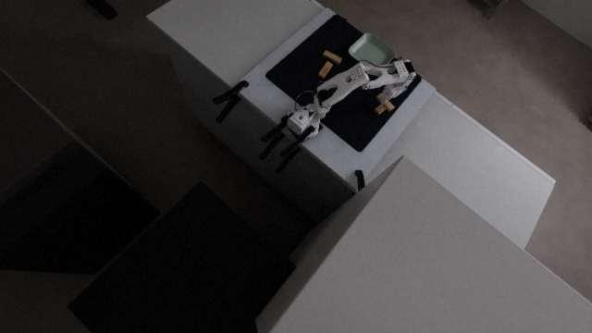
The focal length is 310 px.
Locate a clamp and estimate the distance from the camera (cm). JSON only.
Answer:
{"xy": [280, 136], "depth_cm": 97.0}

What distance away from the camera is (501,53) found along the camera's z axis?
2.280 meters

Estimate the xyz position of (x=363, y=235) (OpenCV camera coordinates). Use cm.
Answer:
(12.3, 12.5, 55.8)

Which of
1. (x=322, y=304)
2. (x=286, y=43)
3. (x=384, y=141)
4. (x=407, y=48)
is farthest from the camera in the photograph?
(x=407, y=48)

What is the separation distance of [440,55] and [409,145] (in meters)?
1.530

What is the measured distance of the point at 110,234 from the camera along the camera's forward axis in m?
1.243

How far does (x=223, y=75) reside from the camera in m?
0.993

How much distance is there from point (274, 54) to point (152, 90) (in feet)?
3.386

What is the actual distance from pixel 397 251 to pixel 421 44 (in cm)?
204.9

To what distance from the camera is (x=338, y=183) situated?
3.444ft

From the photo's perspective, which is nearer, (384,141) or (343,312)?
(343,312)

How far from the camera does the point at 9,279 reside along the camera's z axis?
4.391ft

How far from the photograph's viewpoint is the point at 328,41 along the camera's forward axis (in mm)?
1097

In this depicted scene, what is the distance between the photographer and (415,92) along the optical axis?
1.077 m

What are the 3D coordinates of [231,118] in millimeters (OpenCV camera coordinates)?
(-268, -199, 1287)

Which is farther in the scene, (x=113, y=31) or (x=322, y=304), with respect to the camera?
(x=113, y=31)

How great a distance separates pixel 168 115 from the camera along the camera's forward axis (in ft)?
5.635

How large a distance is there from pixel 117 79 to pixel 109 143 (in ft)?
1.322
